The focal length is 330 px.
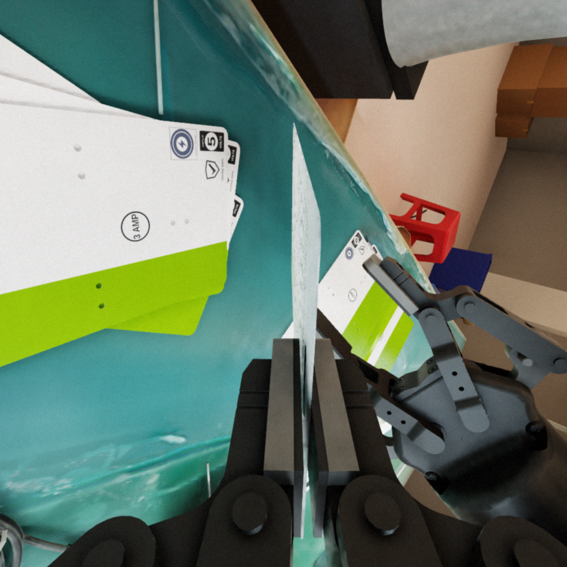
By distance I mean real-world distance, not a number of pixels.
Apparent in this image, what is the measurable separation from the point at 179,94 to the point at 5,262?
11.3 cm

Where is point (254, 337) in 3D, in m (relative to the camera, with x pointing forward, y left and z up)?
(0.296, 0.025, -0.048)

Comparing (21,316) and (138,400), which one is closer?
(21,316)

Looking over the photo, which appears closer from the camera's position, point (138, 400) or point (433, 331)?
point (433, 331)

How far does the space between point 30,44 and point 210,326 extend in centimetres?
17.5

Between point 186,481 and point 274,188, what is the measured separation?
0.828ft

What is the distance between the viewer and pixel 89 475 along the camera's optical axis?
0.656 feet

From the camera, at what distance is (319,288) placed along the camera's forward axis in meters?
0.361

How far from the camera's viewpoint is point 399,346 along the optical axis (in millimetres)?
475

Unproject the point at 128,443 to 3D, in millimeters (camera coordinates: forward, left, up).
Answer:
(216, 101, -104)

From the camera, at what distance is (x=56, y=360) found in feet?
0.538

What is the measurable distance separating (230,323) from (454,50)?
12.28 inches

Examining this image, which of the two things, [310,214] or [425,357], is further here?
[425,357]

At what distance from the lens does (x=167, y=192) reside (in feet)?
0.581

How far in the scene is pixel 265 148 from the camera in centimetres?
23.5

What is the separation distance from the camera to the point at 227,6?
0.589 feet

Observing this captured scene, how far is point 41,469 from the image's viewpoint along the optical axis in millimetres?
175
